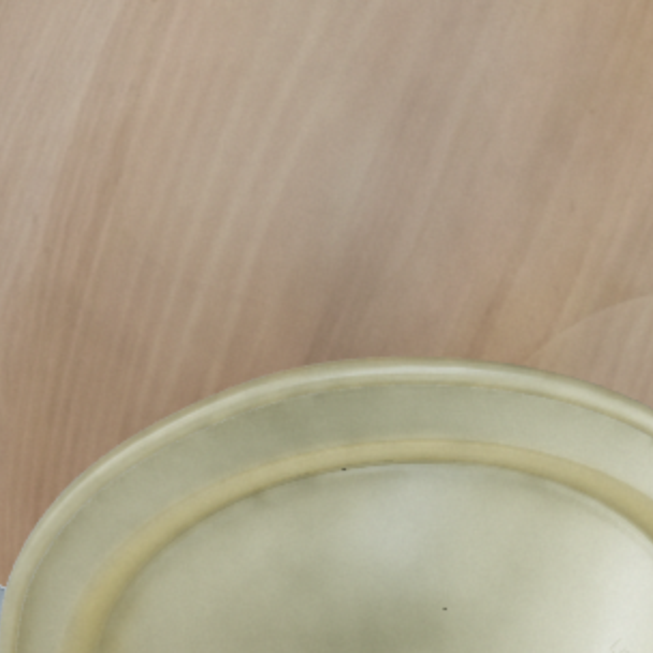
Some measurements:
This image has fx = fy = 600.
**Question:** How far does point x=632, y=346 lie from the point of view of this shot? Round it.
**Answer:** roughly 20cm

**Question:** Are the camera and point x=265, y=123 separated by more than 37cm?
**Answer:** no

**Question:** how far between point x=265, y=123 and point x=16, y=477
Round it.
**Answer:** roughly 17cm

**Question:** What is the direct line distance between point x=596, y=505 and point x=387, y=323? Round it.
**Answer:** roughly 12cm

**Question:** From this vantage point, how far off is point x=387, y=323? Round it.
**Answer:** roughly 20cm

